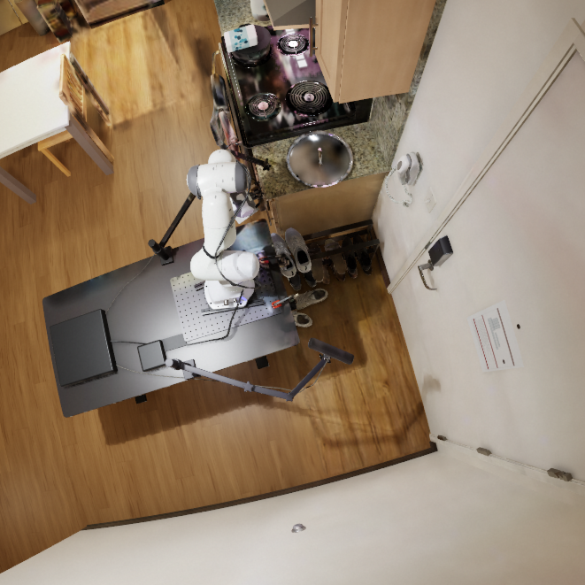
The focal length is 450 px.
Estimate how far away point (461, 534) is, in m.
1.19
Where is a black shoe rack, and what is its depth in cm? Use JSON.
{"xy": [334, 230], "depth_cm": 257.0}
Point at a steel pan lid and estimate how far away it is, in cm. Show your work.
Pixel: (331, 165)
Opposite edges: (285, 159), (352, 159)
Span in the image = 352 - 285 = 67 px
True span ~ 31.7 cm
Depth = focal length * true span / span in the image = 450 * 31.7 / 67 = 212.9 cm
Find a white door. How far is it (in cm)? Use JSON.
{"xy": [566, 292], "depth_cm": 95.8}
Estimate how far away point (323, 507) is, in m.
1.99
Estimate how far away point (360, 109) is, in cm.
197.3
